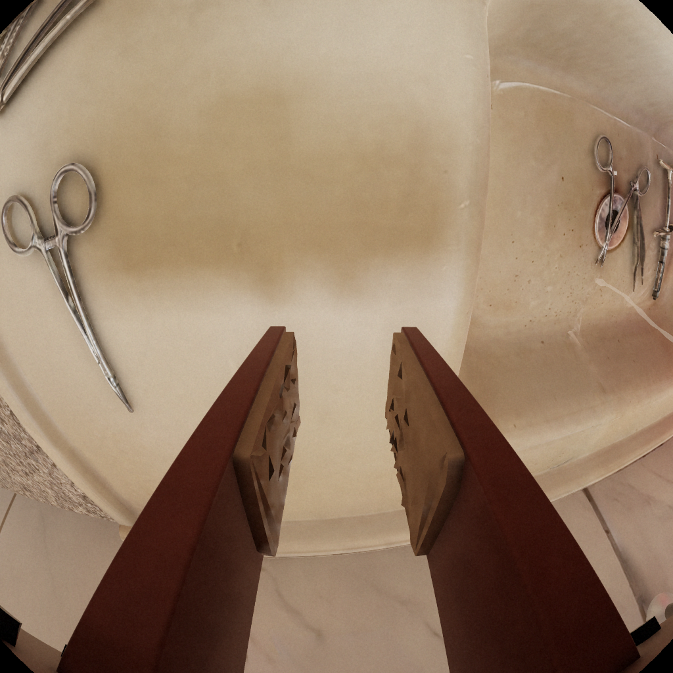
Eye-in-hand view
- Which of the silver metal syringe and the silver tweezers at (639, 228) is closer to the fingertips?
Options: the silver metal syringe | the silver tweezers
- the silver tweezers
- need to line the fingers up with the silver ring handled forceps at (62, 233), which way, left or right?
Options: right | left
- left
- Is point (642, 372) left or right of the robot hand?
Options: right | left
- right
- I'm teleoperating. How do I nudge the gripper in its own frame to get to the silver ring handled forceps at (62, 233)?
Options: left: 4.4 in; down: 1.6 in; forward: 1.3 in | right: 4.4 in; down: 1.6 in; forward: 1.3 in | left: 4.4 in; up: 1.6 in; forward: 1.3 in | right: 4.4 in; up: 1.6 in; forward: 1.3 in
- left: 4.4 in; up: 1.6 in; forward: 1.3 in
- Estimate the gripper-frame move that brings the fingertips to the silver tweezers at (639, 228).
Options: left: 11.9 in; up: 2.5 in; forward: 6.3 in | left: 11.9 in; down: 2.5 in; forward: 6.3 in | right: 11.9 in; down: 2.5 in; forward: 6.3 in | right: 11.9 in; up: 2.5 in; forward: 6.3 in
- right: 11.9 in; up: 2.5 in; forward: 6.3 in
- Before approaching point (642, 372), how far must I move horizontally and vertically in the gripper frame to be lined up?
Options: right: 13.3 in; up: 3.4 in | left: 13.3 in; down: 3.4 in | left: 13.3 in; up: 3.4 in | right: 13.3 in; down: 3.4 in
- right: 13.3 in; down: 3.4 in
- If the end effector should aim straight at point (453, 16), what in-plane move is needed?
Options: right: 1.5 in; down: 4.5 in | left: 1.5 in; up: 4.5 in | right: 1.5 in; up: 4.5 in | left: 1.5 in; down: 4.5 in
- right: 1.5 in; up: 4.5 in
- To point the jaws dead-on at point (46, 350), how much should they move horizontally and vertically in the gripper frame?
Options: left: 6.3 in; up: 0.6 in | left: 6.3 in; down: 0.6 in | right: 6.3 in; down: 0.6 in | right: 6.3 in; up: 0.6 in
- left: 6.3 in; down: 0.6 in
